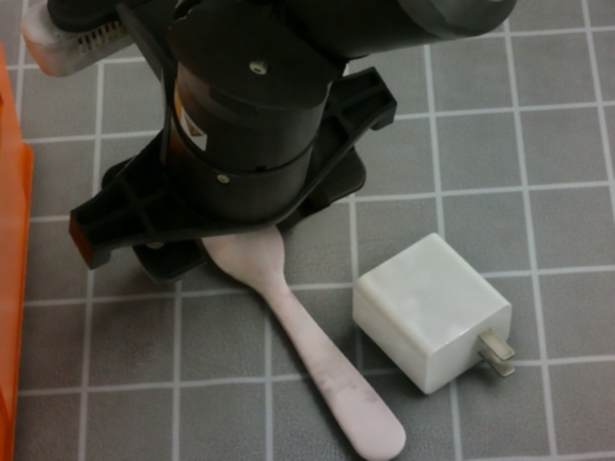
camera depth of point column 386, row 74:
103 cm
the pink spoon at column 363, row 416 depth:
91 cm
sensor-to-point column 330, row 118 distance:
91 cm
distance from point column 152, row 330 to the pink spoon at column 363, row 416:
11 cm
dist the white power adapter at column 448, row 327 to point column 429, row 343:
1 cm
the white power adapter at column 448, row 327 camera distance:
90 cm
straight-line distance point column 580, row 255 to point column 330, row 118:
13 cm
